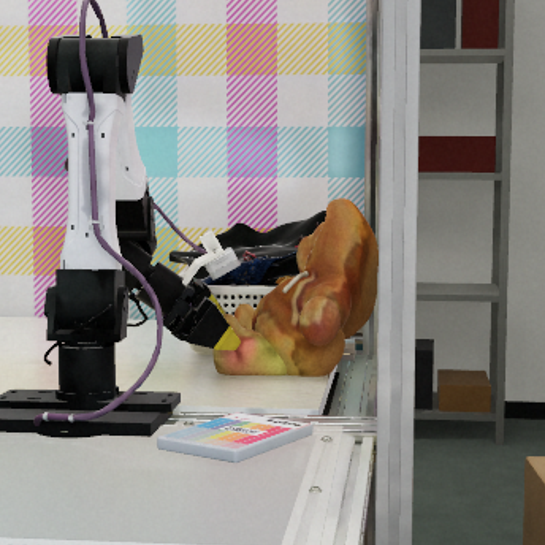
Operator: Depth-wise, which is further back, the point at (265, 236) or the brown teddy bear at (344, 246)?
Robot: the point at (265, 236)
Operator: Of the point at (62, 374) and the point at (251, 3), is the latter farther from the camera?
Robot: yes
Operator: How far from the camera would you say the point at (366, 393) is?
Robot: around 1.77 m
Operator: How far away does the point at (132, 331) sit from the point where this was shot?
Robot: around 1.97 m
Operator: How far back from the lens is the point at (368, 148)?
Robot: around 2.02 m
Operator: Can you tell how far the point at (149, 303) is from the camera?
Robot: around 1.56 m
